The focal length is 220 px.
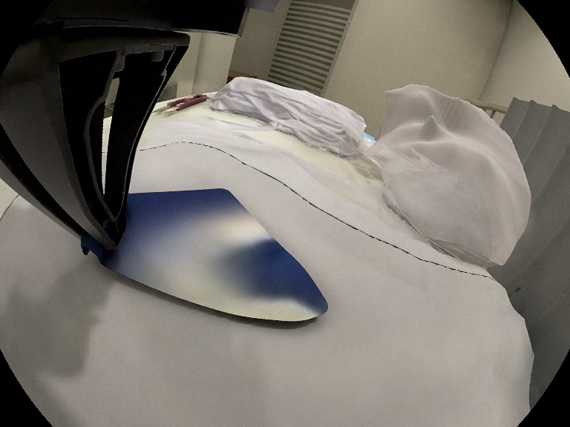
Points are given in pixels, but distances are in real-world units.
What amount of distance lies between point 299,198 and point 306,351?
0.269ft

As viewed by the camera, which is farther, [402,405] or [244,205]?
[244,205]

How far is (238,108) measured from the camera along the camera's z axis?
0.270 meters

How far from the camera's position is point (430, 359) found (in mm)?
66

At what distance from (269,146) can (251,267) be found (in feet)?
0.442

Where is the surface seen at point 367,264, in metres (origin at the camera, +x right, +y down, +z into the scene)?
(0.043, 0.026, 0.105)

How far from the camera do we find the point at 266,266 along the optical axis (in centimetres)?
8.2

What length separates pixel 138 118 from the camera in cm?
5.4

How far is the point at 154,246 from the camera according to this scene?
7.3 cm

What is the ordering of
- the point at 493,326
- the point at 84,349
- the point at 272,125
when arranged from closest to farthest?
the point at 84,349
the point at 493,326
the point at 272,125

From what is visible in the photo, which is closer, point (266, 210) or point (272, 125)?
point (266, 210)

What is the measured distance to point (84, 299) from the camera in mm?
50

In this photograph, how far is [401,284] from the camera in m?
0.098

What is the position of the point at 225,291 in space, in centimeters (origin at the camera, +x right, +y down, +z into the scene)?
(-2.0, 2.7, 6.9)

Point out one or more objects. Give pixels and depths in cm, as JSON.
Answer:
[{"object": "red thread snips", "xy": [202, 98], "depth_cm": 28.0}, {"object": "flat pointed blue sheet", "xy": [213, 250], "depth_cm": 8.0}]

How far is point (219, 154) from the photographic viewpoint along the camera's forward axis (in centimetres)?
13.6

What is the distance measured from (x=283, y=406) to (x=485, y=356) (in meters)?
0.121
